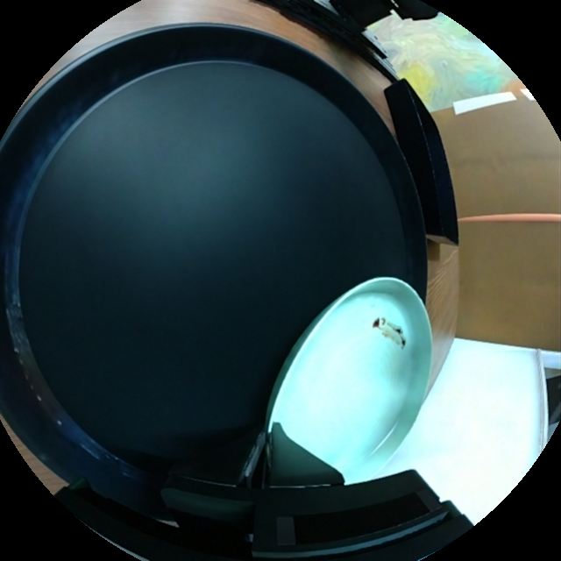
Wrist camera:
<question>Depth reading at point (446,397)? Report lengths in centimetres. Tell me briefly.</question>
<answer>Point (446,397) is at a depth of 39.1 centimetres.</answer>
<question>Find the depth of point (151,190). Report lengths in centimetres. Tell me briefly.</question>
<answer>In this image, the depth of point (151,190) is roughly 7.6 centimetres.</answer>
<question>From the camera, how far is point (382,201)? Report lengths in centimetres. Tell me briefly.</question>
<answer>From the lens, point (382,201) is about 18.6 centimetres away.</answer>
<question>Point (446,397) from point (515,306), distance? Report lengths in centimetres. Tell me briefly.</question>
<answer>Taking depth into account, point (446,397) and point (515,306) are 39.8 centimetres apart.</answer>
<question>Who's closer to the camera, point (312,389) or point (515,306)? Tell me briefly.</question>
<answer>Between point (312,389) and point (515,306), the one that comes first in depth is point (312,389).</answer>
